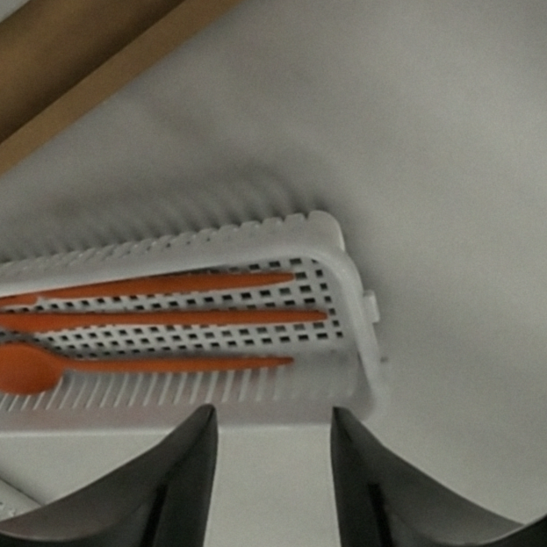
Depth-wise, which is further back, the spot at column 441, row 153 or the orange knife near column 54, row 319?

Farther: the orange knife near column 54, row 319

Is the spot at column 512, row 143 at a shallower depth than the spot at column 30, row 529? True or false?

false

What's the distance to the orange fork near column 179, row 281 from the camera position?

0.232 metres, roughly.

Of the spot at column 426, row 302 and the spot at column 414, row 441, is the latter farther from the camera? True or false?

true

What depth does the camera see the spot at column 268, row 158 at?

Close to 0.198 metres.

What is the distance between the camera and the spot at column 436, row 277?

Roughly 0.215 metres from the viewpoint.

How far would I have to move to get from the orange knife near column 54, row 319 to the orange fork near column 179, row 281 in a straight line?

I'd say 0.085 metres.

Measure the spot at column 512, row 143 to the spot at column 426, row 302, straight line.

Estimated: 0.077 metres.

